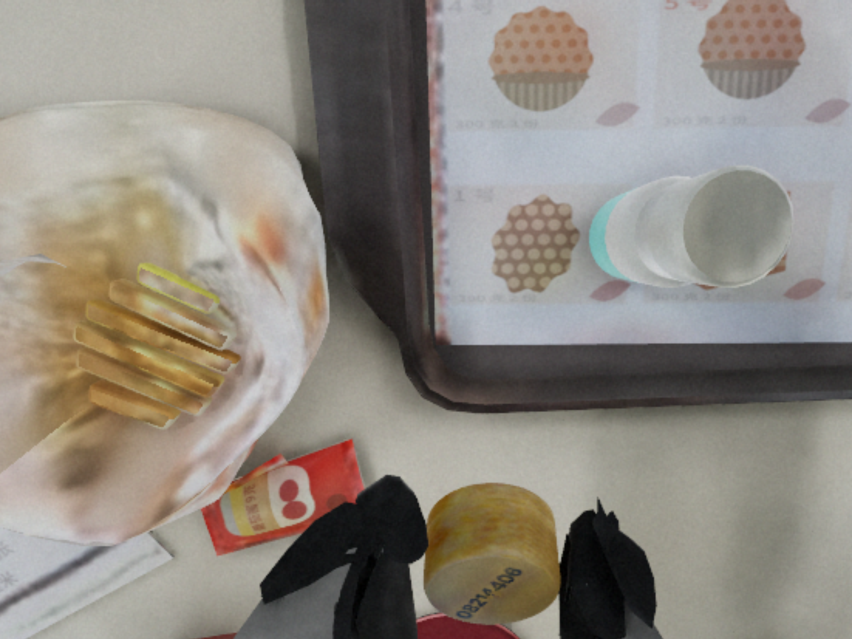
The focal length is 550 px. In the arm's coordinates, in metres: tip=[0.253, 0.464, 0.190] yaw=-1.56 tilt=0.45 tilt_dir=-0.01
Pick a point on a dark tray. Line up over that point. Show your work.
Dark tray: at (376, 56)
Going straight down, the gripper lands at: (487, 393)
Error right in the image ≈ -0.043 m
Error up in the image ≈ 0.136 m
Image right, in the arm's axes = (cos(yaw), sin(yaw)) = (cos(-1.56), sin(-1.56)) = (0.011, -1.000)
Image up, in the arm's axes = (-sin(yaw), cos(yaw)) = (1.000, 0.011)
Move = error right · image right + error up · image up = -0.043 · (0.011, -1.000) + 0.136 · (1.000, 0.011) = (0.136, 0.044) m
Goal = tip + move = (0.253, 0.464) + (0.136, 0.044) = (0.389, 0.508) m
Length of the move = √(0.136² + 0.044²) = 0.143 m
Lined up before the move (within 0.02 m)? 0.143 ≥ 0.02, so no
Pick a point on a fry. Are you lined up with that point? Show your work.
Fry: at (184, 369)
Going straight down, the gripper lands at: (487, 393)
Error right in the image ≈ -0.125 m
Error up in the image ≈ 0.016 m
Image right, in the arm's axes = (cos(yaw), sin(yaw)) = (cos(-1.56), sin(-1.56)) = (0.011, -1.000)
Image up, in the arm's axes = (-sin(yaw), cos(yaw)) = (1.000, 0.011)
Move = error right · image right + error up · image up = -0.125 · (0.011, -1.000) + 0.016 · (1.000, 0.011) = (0.015, 0.125) m
Goal = tip + move = (0.253, 0.464) + (0.015, 0.125) = (0.268, 0.589) m
Length of the move = √(0.015² + 0.125²) = 0.126 m
Lined up (within 0.02 m)? 0.126 ≥ 0.02, so no
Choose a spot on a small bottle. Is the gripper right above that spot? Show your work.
Small bottle: at (631, 254)
Going straight down, the gripper lands at: (487, 393)
Error right in the image ≈ 0.048 m
Error up in the image ≈ 0.061 m
Image right, in the arm's axes = (cos(yaw), sin(yaw)) = (cos(-1.56), sin(-1.56)) = (0.011, -1.000)
Image up, in the arm's axes = (-sin(yaw), cos(yaw)) = (1.000, 0.011)
Move = error right · image right + error up · image up = 0.048 · (0.011, -1.000) + 0.061 · (1.000, 0.011) = (0.062, -0.047) m
Goal = tip + move = (0.253, 0.464) + (0.062, -0.047) = (0.315, 0.417) m
Length of the move = √(0.062² + (-0.047)²) = 0.078 m
Lined up (within 0.02 m)? 0.078 ≥ 0.02, so no
